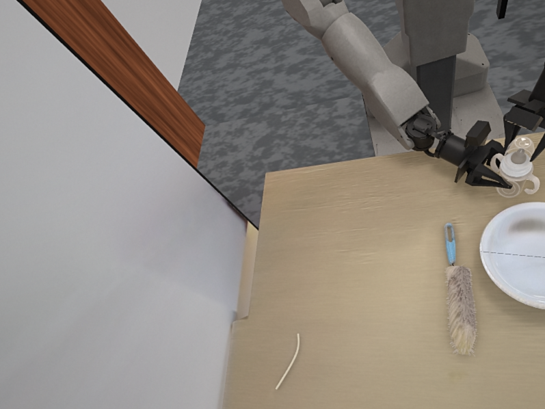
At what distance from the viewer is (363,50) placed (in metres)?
0.779

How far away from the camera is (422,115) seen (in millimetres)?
787

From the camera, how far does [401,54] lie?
1370 mm

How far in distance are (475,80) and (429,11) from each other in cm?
56.0

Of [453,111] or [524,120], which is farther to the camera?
[453,111]

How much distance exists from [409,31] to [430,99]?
0.325m

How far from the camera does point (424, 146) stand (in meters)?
0.801

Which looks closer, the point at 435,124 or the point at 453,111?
the point at 435,124

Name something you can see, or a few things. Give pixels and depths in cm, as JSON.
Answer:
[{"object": "bottle brush", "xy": [458, 332], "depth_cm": 62.0}, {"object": "clear handled container", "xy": [522, 180], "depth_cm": 65.2}, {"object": "clear cap", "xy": [522, 149], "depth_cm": 60.2}]

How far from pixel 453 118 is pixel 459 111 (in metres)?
0.037

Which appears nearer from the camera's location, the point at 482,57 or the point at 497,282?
the point at 497,282

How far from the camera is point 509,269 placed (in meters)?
0.657

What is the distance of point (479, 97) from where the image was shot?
1.395 m

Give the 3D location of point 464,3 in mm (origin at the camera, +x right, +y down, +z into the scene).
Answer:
(517, -536, 926)

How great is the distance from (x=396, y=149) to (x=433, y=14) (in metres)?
0.565

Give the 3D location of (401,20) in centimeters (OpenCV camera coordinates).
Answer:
(37.9, -53.4, 101.6)

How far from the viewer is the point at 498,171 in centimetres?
71.9

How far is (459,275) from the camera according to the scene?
2.166 feet
